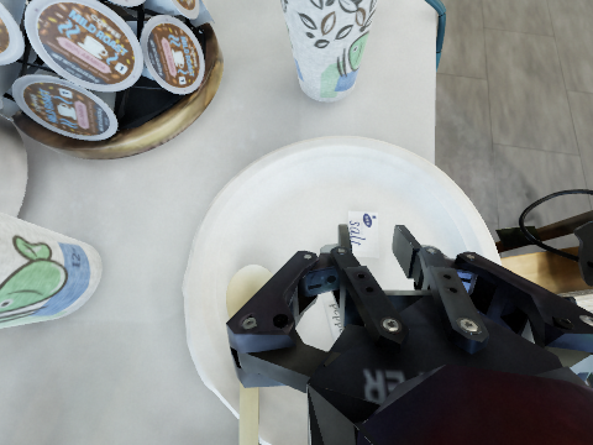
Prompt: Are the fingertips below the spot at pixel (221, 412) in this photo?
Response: No.

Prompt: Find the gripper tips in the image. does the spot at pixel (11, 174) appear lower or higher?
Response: Higher.

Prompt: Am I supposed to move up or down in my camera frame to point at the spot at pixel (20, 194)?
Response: Up.

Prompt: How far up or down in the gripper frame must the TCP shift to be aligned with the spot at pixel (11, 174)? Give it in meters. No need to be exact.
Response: Up 0.04 m.

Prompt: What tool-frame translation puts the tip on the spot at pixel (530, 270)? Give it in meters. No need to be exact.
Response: Right 0.19 m; down 0.07 m; forward 0.06 m.

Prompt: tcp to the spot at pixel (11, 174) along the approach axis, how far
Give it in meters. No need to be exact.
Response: 0.03 m.

